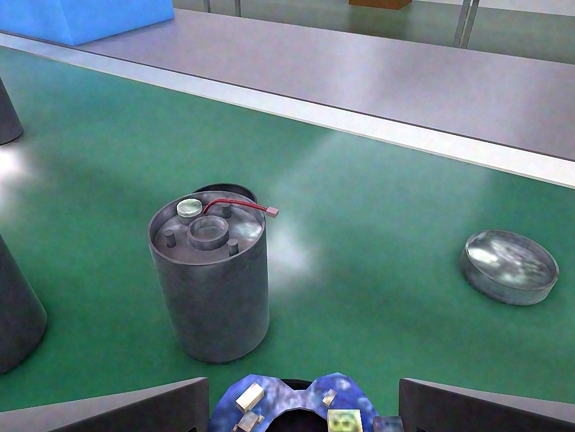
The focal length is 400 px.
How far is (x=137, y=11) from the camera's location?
31.39 inches

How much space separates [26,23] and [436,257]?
0.85 meters

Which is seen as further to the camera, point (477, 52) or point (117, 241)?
point (477, 52)

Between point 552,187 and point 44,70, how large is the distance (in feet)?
2.32

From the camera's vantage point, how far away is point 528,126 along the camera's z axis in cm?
45.8

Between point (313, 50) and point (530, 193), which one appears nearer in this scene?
point (530, 193)

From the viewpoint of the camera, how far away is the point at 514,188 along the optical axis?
0.37m

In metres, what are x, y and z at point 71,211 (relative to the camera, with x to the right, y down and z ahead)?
(-0.185, -0.004, 0.337)

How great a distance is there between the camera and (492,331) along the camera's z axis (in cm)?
24.4

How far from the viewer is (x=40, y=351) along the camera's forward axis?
9.13 inches

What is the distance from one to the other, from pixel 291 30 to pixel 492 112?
467 mm

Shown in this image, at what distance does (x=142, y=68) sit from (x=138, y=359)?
0.52 meters

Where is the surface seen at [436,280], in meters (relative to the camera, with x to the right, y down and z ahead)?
(0.105, 0.045, 0.278)

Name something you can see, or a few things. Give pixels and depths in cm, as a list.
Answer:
- round metallic grey container (507,254): 28.6 cm

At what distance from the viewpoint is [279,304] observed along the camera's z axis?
26.0 centimetres

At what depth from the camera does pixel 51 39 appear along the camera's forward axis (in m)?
0.73

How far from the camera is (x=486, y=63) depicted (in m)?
0.64

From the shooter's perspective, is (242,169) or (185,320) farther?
(242,169)
